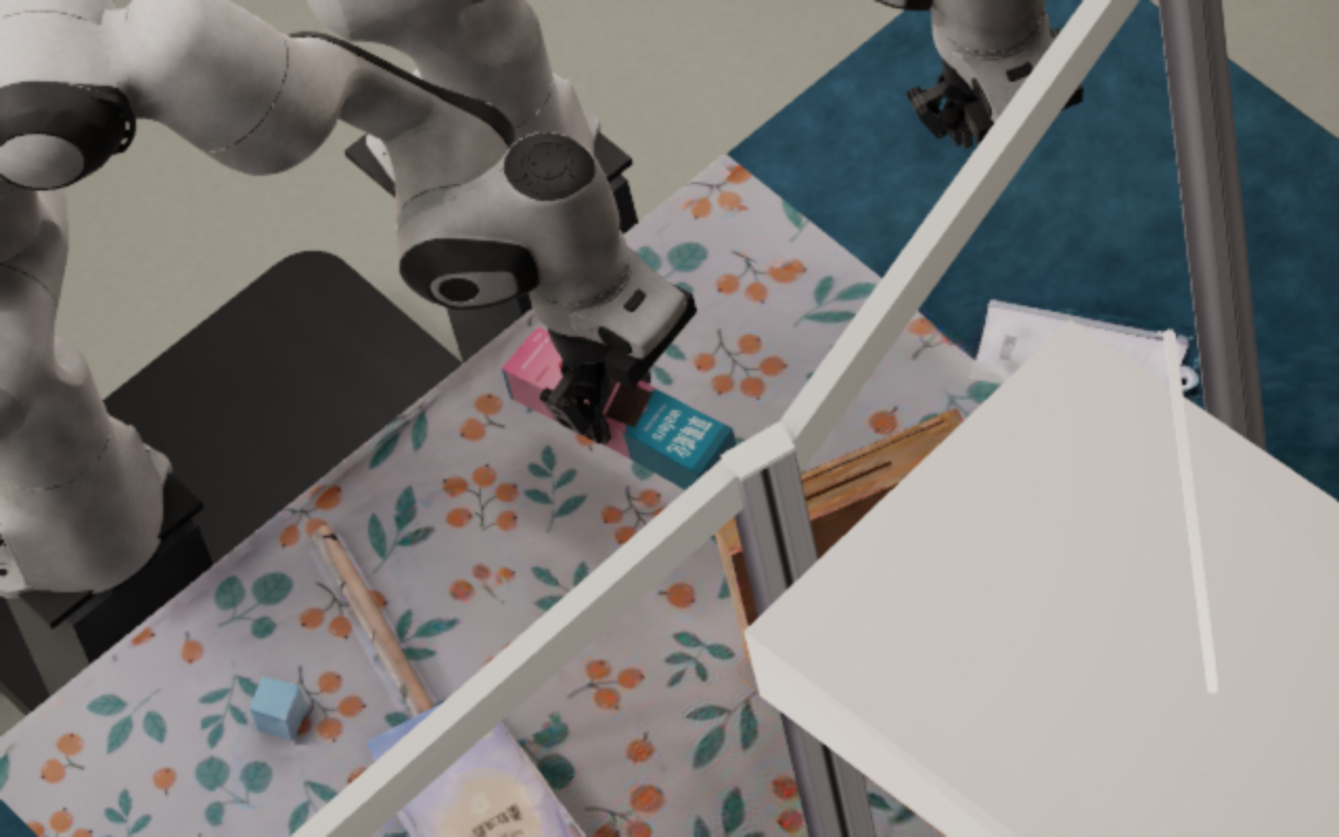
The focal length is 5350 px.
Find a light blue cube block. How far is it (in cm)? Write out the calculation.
Pixel: (287, 699)
Edge pixels: (269, 734), (286, 682)
Size in the image = sqrt((286 - 269)^2 + (734 - 682)^2) = 55 px
Actual size: about 4.8 cm
Distance = focal length * actual size / size in the image = 5350 * 4.8 / 55 = 466.9 cm
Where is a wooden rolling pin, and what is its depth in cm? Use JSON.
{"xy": [417, 693], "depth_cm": 445.2}
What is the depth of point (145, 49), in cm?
404.6
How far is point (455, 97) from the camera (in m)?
4.32
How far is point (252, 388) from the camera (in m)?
5.39
